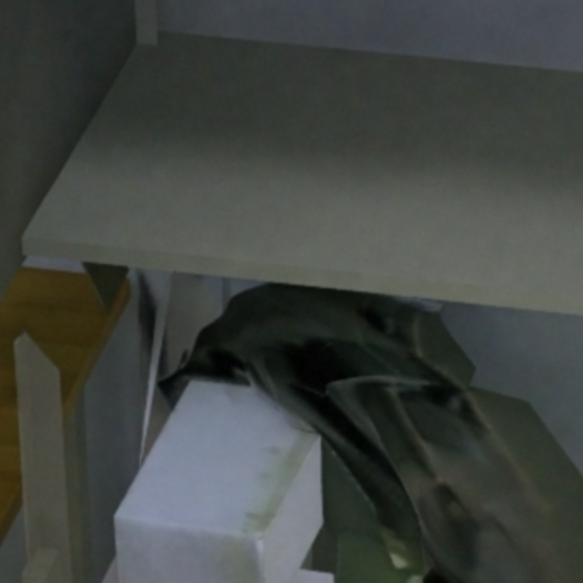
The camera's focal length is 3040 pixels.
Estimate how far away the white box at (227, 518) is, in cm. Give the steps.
Real size ≈ 20.8 cm
Edge pixels: (138, 471), (303, 559)
Size in pixels = √((303 - 138)² + (559 - 471)²) = 187 px
Distance from the camera = focal length × real size / size in pixels = 3040 × 20.8 / 187 = 338.1 cm
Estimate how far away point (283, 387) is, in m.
3.31
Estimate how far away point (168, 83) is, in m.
3.20
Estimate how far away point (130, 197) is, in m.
2.99
